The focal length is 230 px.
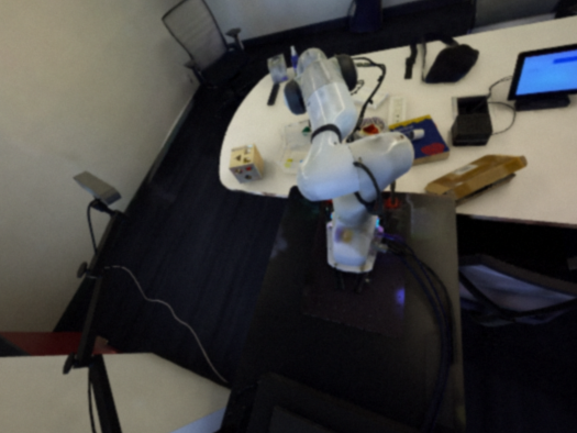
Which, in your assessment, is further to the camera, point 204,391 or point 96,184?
point 204,391

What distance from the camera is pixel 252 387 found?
0.716 metres

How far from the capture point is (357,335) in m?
0.718

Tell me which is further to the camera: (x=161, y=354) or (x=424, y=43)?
(x=161, y=354)

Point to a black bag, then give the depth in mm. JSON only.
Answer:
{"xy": [447, 63], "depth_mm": 1271}

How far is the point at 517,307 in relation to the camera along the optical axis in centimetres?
102.6

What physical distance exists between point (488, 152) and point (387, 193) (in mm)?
524

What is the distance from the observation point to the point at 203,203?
2360mm

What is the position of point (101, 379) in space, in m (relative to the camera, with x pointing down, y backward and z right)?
(0.330, -0.454, -0.381)

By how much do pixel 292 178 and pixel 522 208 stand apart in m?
0.916

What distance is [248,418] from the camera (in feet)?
2.236

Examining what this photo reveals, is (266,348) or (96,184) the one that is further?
(266,348)

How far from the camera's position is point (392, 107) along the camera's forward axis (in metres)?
1.301

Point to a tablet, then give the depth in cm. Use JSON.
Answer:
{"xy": [564, 63], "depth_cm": 98.8}

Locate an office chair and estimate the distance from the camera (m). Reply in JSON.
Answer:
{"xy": [222, 63], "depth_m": 2.508}

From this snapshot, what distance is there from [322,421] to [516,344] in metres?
1.347

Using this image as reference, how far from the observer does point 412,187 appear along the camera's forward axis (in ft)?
3.480

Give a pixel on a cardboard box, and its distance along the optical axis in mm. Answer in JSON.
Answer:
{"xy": [499, 164], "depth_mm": 895}

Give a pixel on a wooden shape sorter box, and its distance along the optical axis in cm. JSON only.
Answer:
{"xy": [258, 167], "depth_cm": 126.5}

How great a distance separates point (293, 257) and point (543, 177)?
3.241 ft

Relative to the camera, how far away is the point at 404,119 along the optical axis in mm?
1242

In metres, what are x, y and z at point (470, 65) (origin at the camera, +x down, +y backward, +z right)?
(-0.761, -1.238, 0.908)
